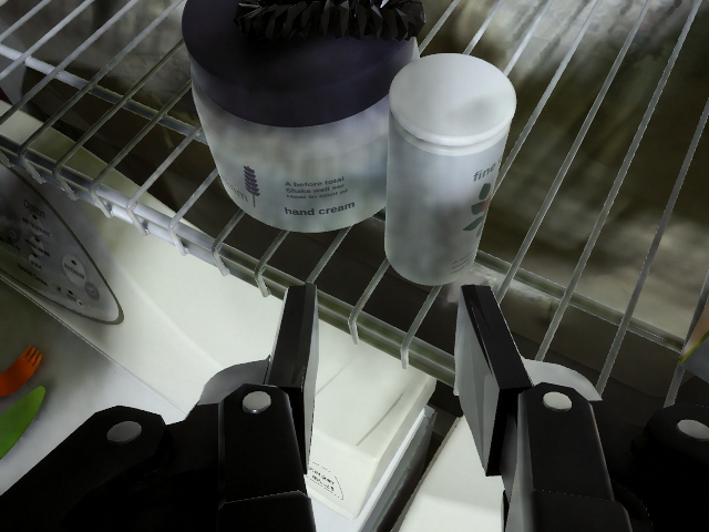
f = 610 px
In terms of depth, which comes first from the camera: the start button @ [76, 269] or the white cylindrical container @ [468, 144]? That's the white cylindrical container.
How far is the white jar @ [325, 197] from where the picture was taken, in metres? The white jar @ [325, 197] sits about 0.255 metres away.
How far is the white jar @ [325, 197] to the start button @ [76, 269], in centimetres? Straight line: 37.0 centimetres.
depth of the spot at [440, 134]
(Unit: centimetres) The camera is 18.6 centimetres from the spot at [440, 134].
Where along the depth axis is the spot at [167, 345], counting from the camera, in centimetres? That's 51.7 centimetres.
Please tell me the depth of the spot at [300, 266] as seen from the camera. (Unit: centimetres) About 112.0 centimetres from the camera.
